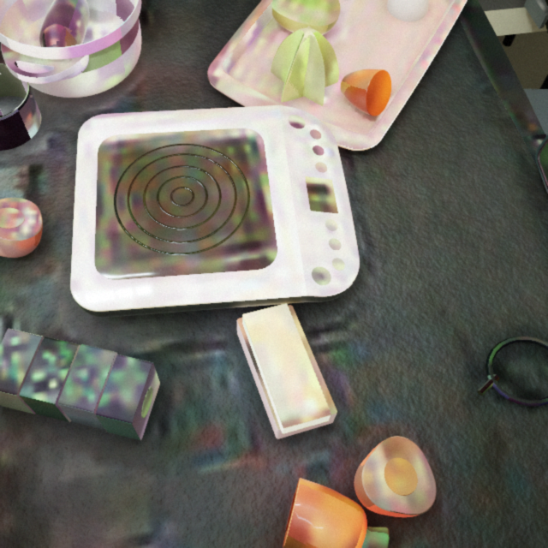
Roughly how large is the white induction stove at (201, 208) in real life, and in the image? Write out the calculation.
True size ≈ 18.3 cm
Edge pixels: (73, 218), (349, 198)
Size in the image = √((349 - 73)² + (218 - 198)²) = 277 px
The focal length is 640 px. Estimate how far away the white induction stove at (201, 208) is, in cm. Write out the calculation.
Depth = focal length · true size / size in the image = 640 · 18.3 / 277 = 42.3 cm
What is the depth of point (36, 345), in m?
0.367
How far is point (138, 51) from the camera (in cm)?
50.7
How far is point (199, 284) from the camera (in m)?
0.393
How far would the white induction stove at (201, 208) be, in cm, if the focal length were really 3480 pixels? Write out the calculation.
Depth = focal length · true size / size in the image = 3480 · 18.3 / 277 = 229.9 cm
